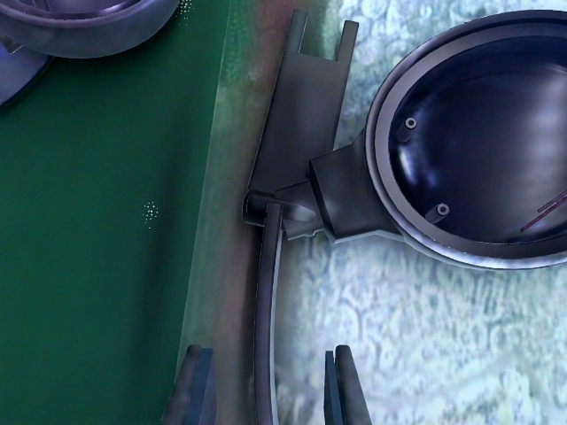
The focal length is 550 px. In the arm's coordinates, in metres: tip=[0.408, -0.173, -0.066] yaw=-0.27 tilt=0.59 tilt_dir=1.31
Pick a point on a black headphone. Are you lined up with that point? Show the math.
Black headphone: pixel (498, 134)
Going straight down, the gripper lands at: (270, 375)
Error right in the picture ~ 0.083 m
Error up in the picture ~ 0.083 m
Picture right, in the arm's axes = (cos(yaw), sin(yaw)) = (cos(-0.27), sin(-0.27)) = (0.964, -0.267)
Picture up, in the arm's axes = (-sin(yaw), cos(yaw)) = (0.267, 0.964)
Move = error right * picture right + error up * picture up = 0.083 * (0.964, -0.267) + 0.083 * (0.267, 0.964) = (0.102, 0.058) m
New position = tip + move = (0.408, -0.173) + (0.102, 0.058) = (0.510, -0.115) m
Distance to move = sqrt(0.102**2 + 0.058**2) = 0.117 m
Lined up (within 0.02 m)? 0.117 >= 0.02, so no
